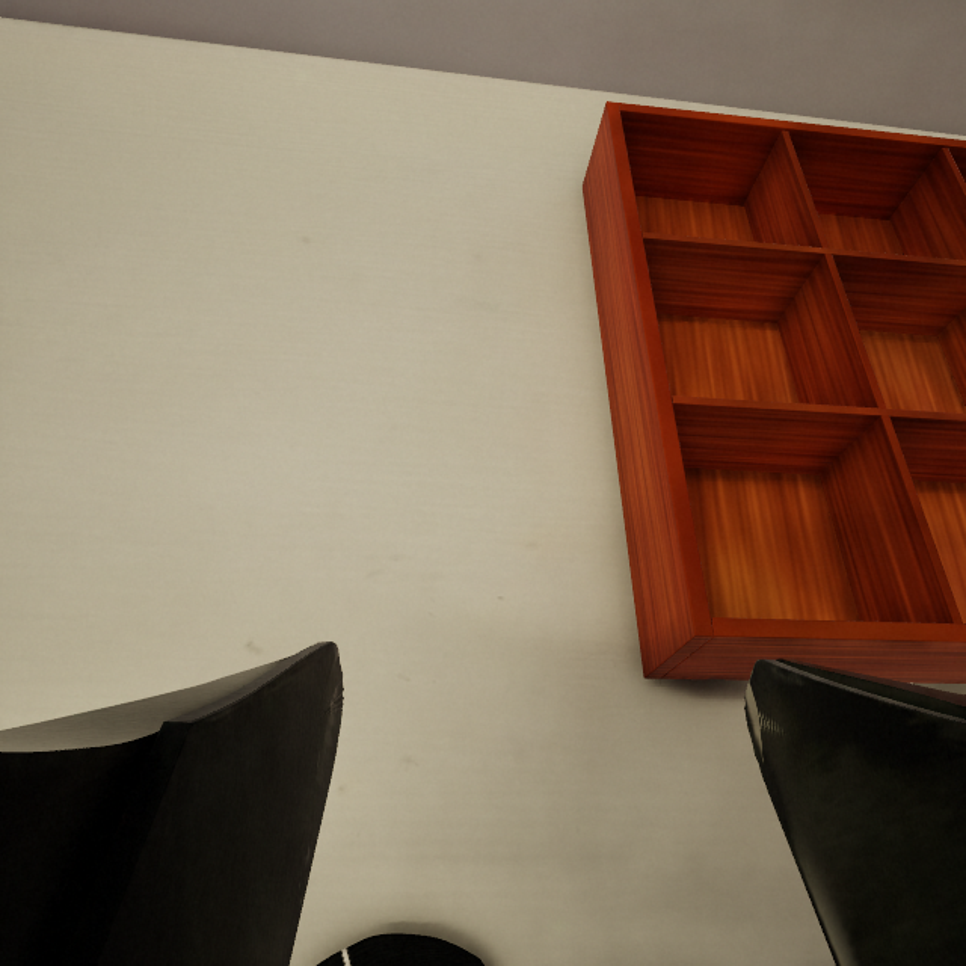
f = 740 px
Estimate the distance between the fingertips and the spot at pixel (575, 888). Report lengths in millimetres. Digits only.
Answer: 154
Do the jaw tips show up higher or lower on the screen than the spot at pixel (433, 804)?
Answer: Higher.
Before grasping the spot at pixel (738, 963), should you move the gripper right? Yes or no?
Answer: Yes.
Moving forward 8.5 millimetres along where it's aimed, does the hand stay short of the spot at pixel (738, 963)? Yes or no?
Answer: Yes.
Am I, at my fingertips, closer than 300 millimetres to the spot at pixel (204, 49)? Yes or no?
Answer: No.
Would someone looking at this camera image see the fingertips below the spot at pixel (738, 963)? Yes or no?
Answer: No.
